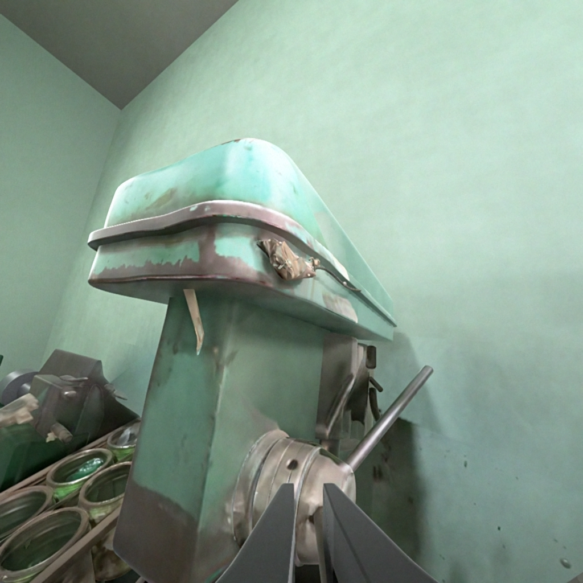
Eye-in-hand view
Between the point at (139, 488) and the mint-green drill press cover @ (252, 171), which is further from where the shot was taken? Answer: the point at (139, 488)
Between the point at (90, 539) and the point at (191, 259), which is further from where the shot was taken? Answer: the point at (90, 539)
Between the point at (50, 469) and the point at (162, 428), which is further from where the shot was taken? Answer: the point at (50, 469)
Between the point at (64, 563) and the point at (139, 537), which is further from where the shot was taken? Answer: the point at (64, 563)
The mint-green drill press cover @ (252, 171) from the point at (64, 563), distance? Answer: 66.7 cm
